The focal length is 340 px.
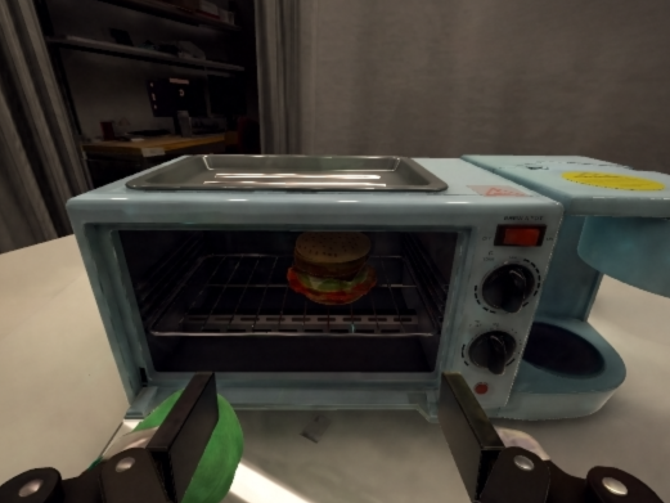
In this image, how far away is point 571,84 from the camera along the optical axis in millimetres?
816

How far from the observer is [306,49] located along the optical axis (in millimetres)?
1082

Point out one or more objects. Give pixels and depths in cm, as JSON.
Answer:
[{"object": "toy burger", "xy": [344, 269], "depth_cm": 28.7}, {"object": "gray metal tray", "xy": [396, 175], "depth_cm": 33.4}]

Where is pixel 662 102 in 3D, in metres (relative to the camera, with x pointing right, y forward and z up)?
(0.728, 0.751, 0.332)

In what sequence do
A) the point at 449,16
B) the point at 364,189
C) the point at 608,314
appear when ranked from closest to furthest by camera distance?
the point at 364,189 → the point at 608,314 → the point at 449,16

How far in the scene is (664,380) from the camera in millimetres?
350

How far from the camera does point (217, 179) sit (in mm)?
308

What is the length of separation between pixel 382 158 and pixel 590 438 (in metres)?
0.313

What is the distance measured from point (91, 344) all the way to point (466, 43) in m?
1.036

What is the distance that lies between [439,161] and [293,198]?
206 millimetres

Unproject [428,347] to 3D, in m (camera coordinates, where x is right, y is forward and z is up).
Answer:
(0.086, 0.312, -0.088)

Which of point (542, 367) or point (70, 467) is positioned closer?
point (70, 467)

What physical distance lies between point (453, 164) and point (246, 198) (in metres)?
0.225

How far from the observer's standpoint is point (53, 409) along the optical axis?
31.1 centimetres

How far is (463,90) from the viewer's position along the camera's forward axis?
93.1 cm

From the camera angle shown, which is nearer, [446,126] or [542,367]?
[542,367]

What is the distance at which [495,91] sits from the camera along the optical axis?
896 mm

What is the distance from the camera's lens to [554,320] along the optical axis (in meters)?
0.375
